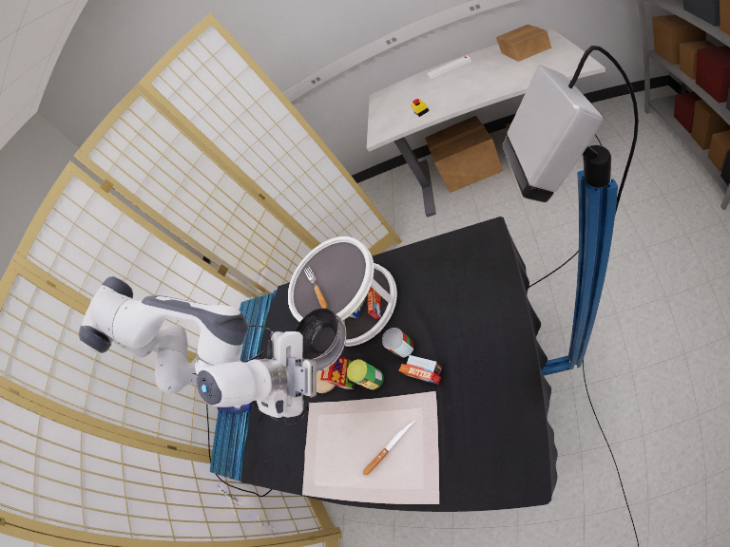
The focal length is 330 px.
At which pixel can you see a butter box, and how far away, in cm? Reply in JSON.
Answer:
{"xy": [427, 375], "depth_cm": 79.9}

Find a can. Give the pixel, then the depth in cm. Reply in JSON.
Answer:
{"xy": [396, 339], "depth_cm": 87.3}

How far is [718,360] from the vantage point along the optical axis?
32.53 inches

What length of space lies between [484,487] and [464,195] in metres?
1.900

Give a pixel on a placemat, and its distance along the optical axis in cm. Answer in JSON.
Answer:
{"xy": [345, 438], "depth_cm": 87.3}

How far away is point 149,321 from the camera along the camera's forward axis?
0.592m

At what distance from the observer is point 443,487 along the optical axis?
669 millimetres

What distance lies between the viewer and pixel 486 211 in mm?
1985

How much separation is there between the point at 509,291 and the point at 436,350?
10.38 inches

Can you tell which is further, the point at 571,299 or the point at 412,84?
the point at 412,84

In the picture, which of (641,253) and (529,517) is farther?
(641,253)

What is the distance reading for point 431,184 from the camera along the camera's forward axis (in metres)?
2.344

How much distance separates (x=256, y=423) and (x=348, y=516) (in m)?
0.896

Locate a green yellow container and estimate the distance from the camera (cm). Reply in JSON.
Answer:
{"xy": [363, 375], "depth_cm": 84.4}

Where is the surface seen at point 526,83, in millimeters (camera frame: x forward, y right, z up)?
(1324, 822, 972)

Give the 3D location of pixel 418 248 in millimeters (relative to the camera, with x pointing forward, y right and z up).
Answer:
(1098, 183, 86)

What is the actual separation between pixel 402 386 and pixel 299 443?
1.305 feet

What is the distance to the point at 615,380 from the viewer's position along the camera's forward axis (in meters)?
1.122

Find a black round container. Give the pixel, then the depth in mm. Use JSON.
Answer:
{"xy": [325, 324], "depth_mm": 846}

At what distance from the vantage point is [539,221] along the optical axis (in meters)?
1.739

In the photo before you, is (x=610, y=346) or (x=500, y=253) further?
(x=610, y=346)

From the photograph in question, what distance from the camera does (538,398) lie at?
2.190 feet
